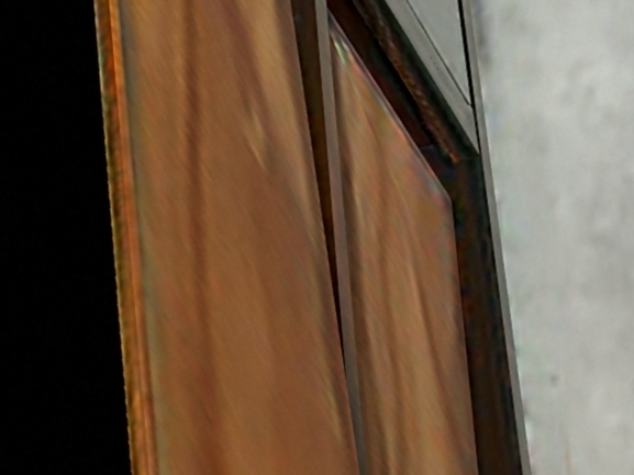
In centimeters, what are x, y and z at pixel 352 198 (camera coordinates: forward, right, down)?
(53.3, 1.0, -1.1)

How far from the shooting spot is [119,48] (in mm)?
366

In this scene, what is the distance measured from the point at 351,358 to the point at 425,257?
5.41 inches

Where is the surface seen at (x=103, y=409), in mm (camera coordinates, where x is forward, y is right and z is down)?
(467, -50, 41)

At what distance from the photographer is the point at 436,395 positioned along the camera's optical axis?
571mm

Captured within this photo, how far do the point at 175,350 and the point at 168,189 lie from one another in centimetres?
3.7

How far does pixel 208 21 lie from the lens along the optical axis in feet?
1.401

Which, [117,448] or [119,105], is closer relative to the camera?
[119,105]

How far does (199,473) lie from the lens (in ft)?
1.109

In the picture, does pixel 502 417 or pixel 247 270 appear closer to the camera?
pixel 247 270

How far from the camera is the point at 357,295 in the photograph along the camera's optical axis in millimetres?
516

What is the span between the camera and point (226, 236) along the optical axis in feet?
1.292

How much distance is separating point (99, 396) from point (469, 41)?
262 mm

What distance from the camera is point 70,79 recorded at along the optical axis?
0.520 metres

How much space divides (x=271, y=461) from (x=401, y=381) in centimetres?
16.3

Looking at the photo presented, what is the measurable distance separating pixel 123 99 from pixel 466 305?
0.288 meters

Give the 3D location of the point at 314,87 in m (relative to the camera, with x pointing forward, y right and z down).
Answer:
(0.497, -0.001, -0.038)

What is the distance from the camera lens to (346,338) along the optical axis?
46.3 cm

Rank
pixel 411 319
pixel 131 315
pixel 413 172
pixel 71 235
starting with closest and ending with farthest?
pixel 131 315, pixel 71 235, pixel 411 319, pixel 413 172

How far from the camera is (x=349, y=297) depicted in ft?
1.554

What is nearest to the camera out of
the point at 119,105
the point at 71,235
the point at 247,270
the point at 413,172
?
the point at 119,105

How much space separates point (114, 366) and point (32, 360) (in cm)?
2.3
